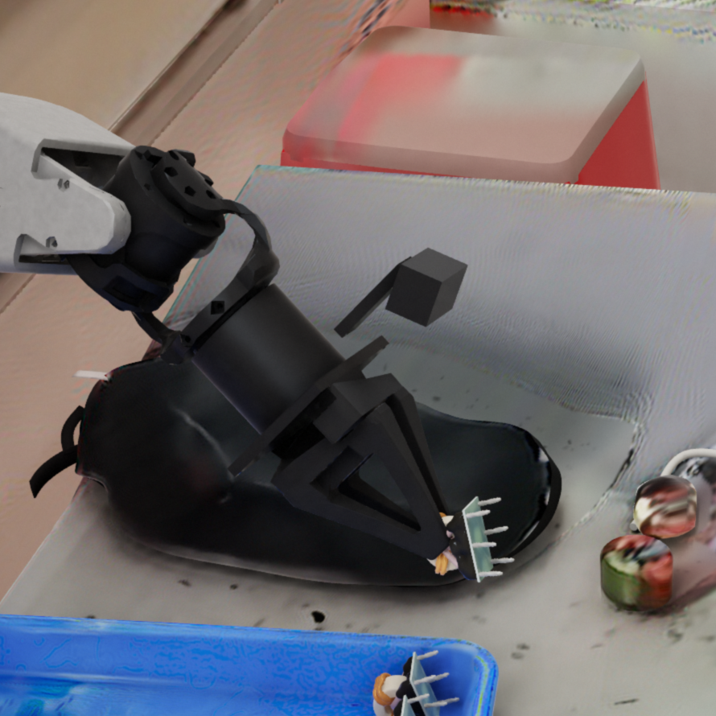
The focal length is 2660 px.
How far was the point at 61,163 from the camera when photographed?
1374 mm

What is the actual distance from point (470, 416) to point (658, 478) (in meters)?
0.158

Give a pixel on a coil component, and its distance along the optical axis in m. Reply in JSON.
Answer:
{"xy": [468, 548], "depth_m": 1.305}

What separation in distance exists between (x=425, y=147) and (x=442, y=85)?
0.474ft

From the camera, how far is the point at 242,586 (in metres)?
1.512

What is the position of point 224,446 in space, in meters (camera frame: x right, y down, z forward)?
(-0.077, 0.051, 1.521)

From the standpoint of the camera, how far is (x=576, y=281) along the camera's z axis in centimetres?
182.1

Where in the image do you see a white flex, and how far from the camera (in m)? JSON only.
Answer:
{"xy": [691, 453], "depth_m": 1.600}

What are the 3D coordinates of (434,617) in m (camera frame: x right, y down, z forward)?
(0.042, 0.144, 1.478)

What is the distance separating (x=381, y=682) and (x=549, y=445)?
299 mm

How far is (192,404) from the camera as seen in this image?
5.042 ft

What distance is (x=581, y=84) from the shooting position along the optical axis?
2.740 meters

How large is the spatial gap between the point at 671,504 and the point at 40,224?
430mm

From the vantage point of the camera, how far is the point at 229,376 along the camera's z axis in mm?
1310

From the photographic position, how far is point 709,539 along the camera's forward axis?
153.5cm

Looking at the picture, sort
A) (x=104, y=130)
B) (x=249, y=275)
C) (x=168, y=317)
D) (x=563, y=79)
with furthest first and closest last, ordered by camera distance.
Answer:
(x=563, y=79) → (x=168, y=317) → (x=104, y=130) → (x=249, y=275)

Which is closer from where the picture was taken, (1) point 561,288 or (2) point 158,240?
(2) point 158,240

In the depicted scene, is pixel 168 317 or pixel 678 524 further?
pixel 168 317

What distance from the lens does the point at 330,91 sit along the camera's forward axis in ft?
9.017
